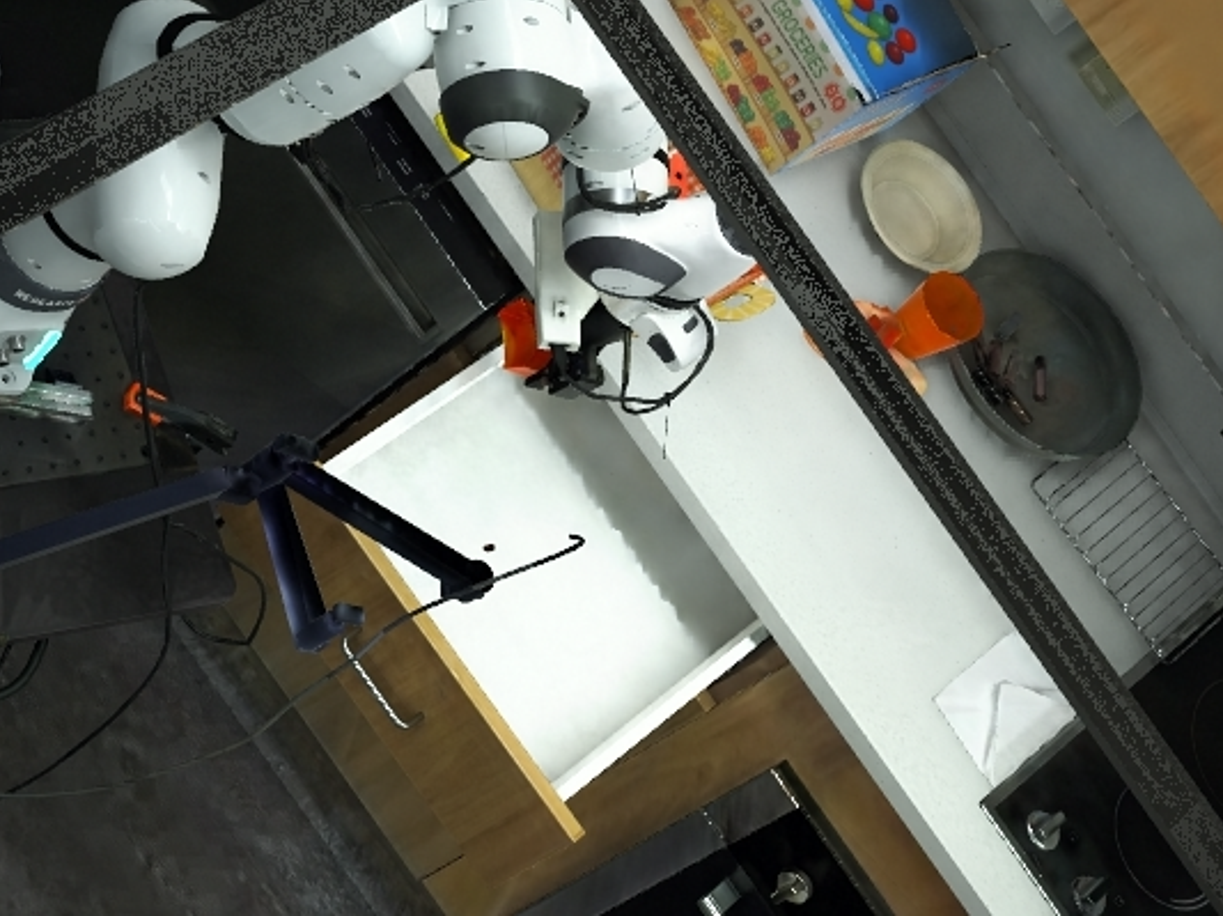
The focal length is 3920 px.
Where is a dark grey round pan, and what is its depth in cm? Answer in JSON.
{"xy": [1084, 396], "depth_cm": 419.1}
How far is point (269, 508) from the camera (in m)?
3.275
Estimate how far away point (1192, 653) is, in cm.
413.8
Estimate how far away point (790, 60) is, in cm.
401.2
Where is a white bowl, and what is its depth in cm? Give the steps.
Pixel: (948, 237)
Opposite edges: (868, 156), (972, 260)
Size in pixels = sqrt((972 - 868)**2 + (260 - 156)**2) = 147 px
Physical size ~ 15.7 cm
Distance from the camera = focal length * physical size / size in pixels = 3920 * 15.7 / 147 = 418.7 cm
